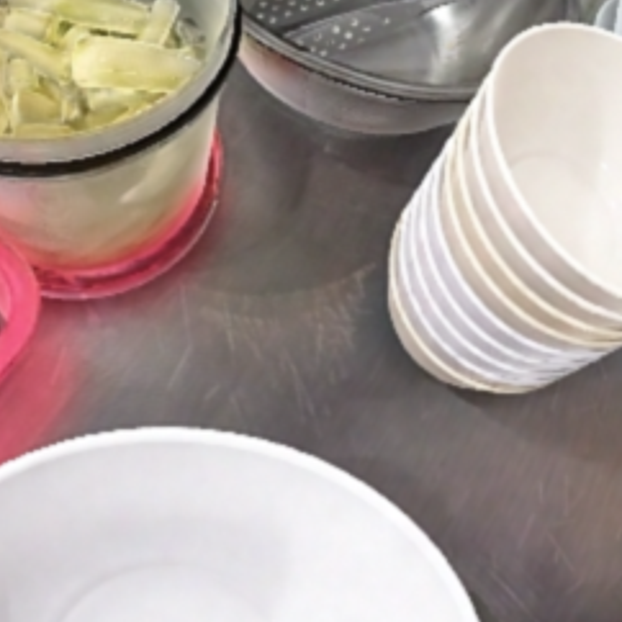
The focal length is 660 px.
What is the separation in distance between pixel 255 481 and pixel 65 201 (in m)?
0.135

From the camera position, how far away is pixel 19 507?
9.1cm

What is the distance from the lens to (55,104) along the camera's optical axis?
0.697 feet

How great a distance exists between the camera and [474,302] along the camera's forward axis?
0.632 feet

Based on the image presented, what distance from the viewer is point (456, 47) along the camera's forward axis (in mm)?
340

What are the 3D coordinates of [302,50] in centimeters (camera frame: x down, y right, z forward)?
(-9.4, -0.1, 22.5)

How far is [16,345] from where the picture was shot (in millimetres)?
204

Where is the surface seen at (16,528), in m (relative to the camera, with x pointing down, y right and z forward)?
(0.037, -0.045, 0.095)

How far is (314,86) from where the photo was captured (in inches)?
9.84

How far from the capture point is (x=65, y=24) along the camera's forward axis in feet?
0.738

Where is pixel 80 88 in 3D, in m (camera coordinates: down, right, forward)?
(-0.081, -0.083, 0.219)

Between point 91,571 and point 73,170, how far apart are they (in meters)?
0.115

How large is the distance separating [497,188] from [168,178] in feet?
0.371

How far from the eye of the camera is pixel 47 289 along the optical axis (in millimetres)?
252

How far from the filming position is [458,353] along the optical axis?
22.9 centimetres
